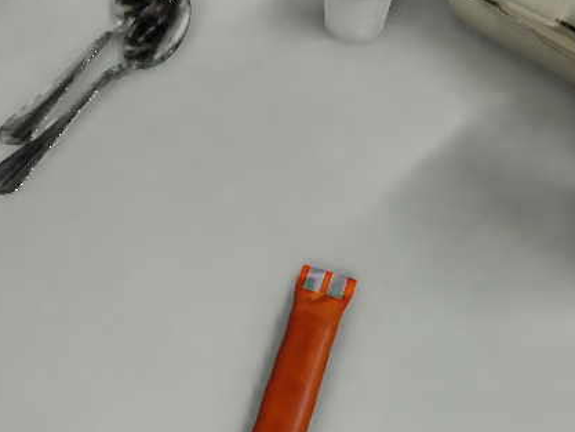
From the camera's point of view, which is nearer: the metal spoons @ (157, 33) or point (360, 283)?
point (360, 283)

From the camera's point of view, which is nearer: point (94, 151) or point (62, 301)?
point (62, 301)

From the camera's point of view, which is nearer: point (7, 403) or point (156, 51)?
point (7, 403)

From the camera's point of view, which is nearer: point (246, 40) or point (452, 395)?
point (452, 395)

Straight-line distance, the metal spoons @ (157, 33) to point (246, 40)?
0.055 metres

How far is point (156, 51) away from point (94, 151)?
0.082 metres

